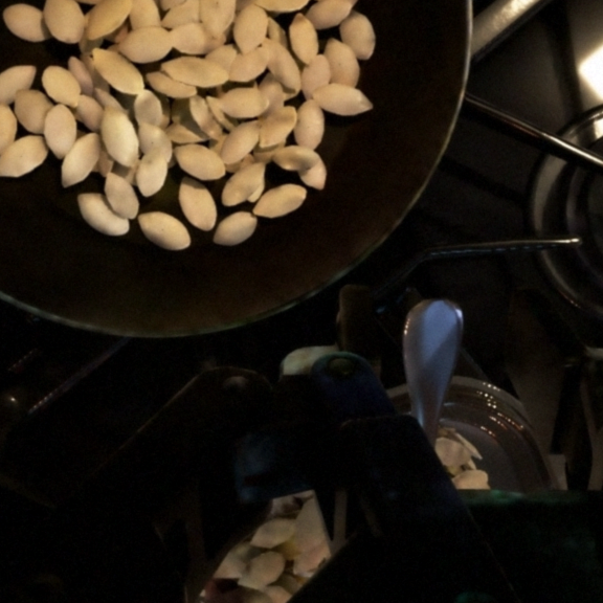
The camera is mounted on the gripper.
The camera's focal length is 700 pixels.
What's the length of the vector from the grate near (489,27) to the spoon near (429,331)?
Answer:
173 millimeters.
Depth comparison between the pumpkin seed near (97,214) and the spoon near (429,331): which is farther?
Answer:
The pumpkin seed.
How much is the distance from pixel (488,500) to the pumpkin seed near (97,214)?
Answer:
196 millimeters.
Guess how far the grate near (489,27) is from the lens.
Answer:
292 millimeters.
How far off is pixel (479,588) from pixel (28,226)?
Answer:
217 millimeters.
How much distance separates the camera from pixel (488,500)?
Answer:
97 millimeters.
How far away from the viewer does pixel (511,538) sit?
Answer:
89 millimeters.
